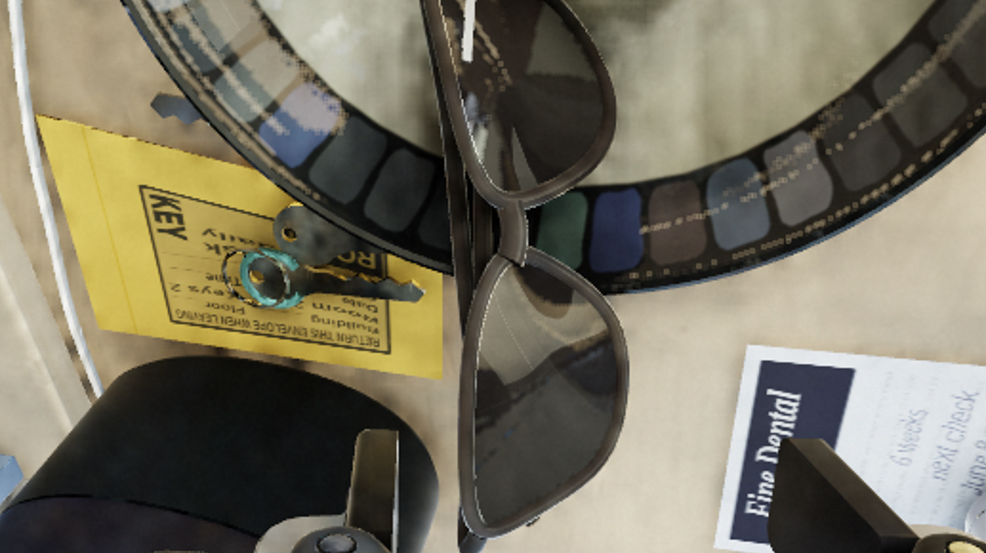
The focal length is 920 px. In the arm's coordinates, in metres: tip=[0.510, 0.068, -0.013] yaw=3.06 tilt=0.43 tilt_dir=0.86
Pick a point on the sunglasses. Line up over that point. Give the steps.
Sunglasses: pixel (557, 98)
Going straight down, the gripper lands at: (613, 294)
Offset right in the picture ≈ -0.020 m
Offset up in the picture ≈ 0.038 m
Picture right, in the arm's axes = (cos(yaw), sin(yaw)) = (cos(3.06), sin(3.06)) = (-0.997, 0.082)
Picture up, in the arm's axes = (-sin(yaw), cos(yaw)) = (-0.082, -0.997)
Move = offset right × picture right + offset up × picture up = -0.020 × (-0.997, 0.082) + 0.038 × (-0.082, -0.997) = (0.017, -0.040) m
Goal = tip + move = (0.510, 0.068) + (0.017, -0.040) = (0.527, 0.028) m
Length of the move = √(0.017² + (-0.040)²) = 0.043 m
Lined up before moving (within 0.02 m)? 0.043 ≥ 0.02, so no
